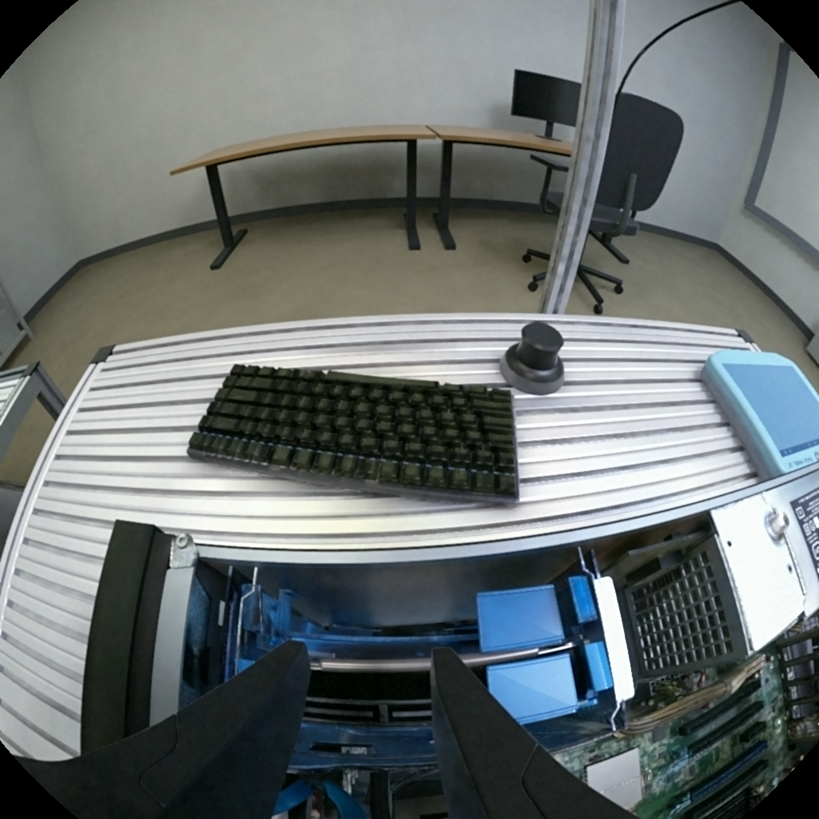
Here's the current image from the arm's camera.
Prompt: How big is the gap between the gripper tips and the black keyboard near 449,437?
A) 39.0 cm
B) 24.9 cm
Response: B

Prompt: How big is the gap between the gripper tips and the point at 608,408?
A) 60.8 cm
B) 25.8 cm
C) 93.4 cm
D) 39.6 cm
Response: D

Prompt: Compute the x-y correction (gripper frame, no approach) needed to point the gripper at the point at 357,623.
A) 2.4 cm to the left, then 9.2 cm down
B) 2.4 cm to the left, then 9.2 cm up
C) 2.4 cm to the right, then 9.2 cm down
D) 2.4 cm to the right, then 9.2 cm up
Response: A

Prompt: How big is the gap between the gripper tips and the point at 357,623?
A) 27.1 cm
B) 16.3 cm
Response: B

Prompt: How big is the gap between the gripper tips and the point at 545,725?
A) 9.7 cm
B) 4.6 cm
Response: A

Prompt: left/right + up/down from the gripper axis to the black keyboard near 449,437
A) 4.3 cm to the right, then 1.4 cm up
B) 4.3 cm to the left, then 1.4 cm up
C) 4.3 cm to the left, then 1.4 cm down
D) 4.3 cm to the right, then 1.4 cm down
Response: A

